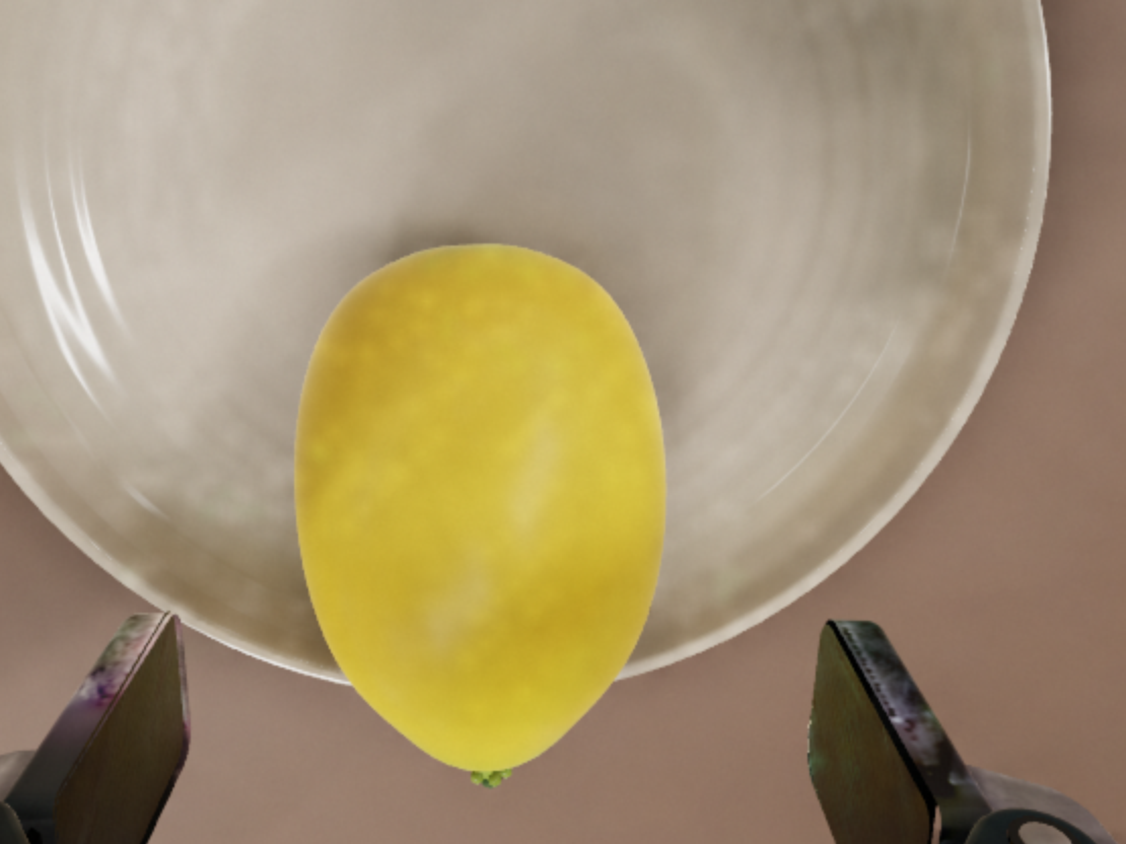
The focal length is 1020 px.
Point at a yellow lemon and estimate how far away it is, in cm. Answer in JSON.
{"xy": [498, 425], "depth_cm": 14.7}
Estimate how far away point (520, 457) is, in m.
0.147
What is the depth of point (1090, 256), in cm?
20.8
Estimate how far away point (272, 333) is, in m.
0.207
